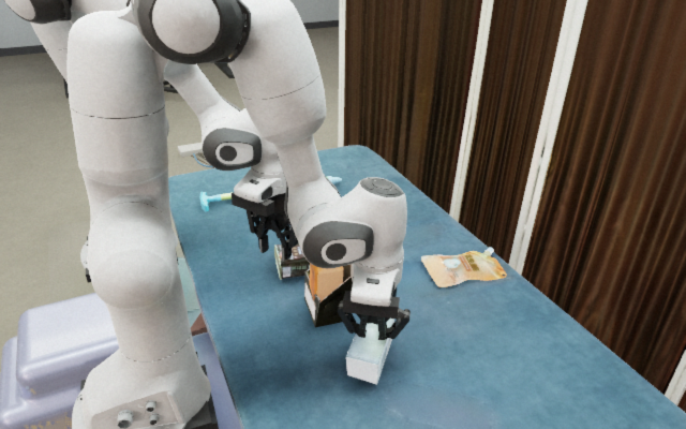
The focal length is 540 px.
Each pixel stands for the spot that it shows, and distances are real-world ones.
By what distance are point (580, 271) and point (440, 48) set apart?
100.2cm

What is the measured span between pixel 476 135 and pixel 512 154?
35.5cm

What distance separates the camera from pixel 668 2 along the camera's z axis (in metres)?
1.270

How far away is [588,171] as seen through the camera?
1.561 metres

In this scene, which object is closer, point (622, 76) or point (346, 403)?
point (346, 403)

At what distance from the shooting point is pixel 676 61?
1295mm

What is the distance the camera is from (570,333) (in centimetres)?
110.5

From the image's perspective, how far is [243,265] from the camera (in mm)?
1292

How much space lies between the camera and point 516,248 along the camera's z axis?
73.09 inches

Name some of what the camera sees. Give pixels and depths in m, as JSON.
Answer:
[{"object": "white box", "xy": [362, 366], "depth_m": 0.949}, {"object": "orange spout pouch", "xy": [456, 271], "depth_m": 1.246}]

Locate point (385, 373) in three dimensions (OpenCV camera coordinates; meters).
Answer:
(0.079, 0.298, 1.005)

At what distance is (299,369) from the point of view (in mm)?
1012

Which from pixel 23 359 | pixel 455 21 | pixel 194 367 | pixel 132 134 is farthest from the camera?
pixel 455 21

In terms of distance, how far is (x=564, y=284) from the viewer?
69.13 inches

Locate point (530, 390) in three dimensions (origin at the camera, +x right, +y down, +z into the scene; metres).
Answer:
(0.340, 0.320, 0.974)

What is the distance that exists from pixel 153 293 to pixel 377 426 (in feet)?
1.492

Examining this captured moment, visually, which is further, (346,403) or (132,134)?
(346,403)

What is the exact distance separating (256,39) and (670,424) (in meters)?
0.914
